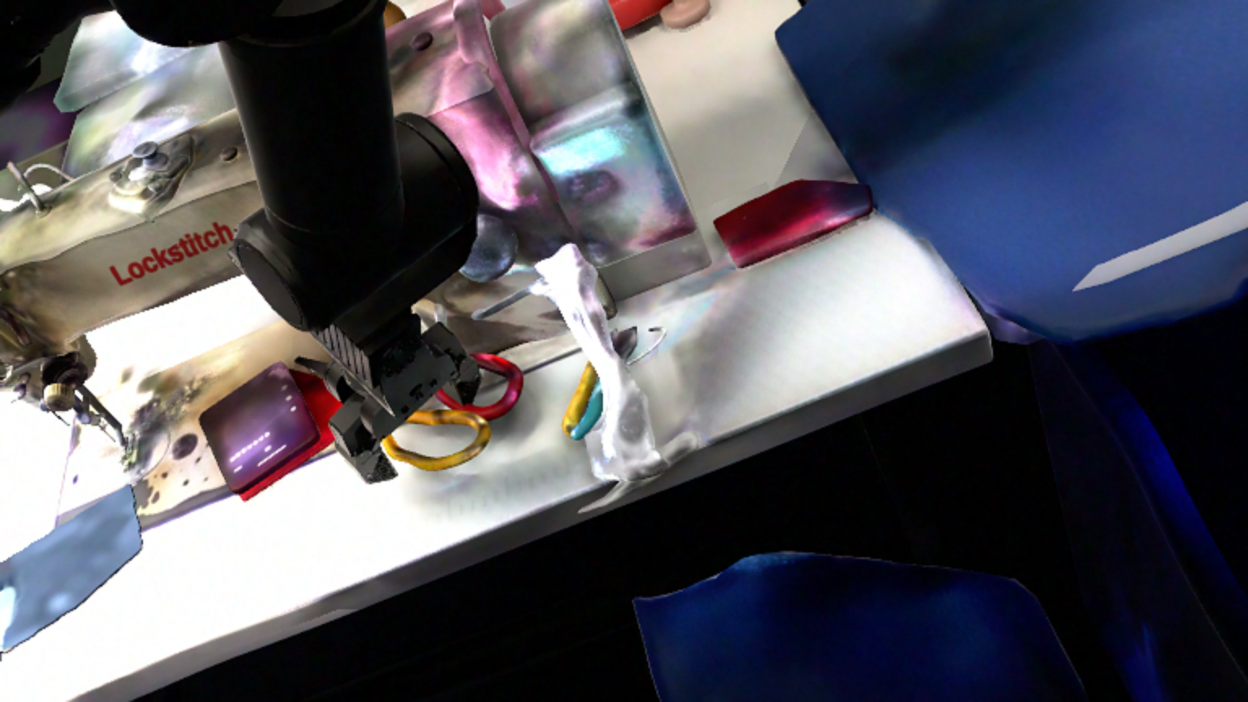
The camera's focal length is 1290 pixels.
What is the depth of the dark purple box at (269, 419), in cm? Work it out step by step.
Real size ≈ 9.3 cm
Edges: (214, 457), (303, 398)
Size in pixels = √((303 − 214)² + (457 − 398)²) = 107 px
Depth = focal length × real size ÷ size in pixels = 1290 × 9.3 ÷ 107 = 112.1 cm
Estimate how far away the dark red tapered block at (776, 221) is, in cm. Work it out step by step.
Real size ≈ 12.2 cm
Edges: (725, 246), (859, 183)
Size in pixels = √((859 − 725)² + (246 − 183)²) = 148 px
Depth = focal length × real size ÷ size in pixels = 1290 × 12.2 ÷ 148 = 106.3 cm
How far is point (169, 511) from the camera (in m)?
1.132
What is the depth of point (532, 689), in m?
1.722
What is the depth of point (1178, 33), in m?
1.044
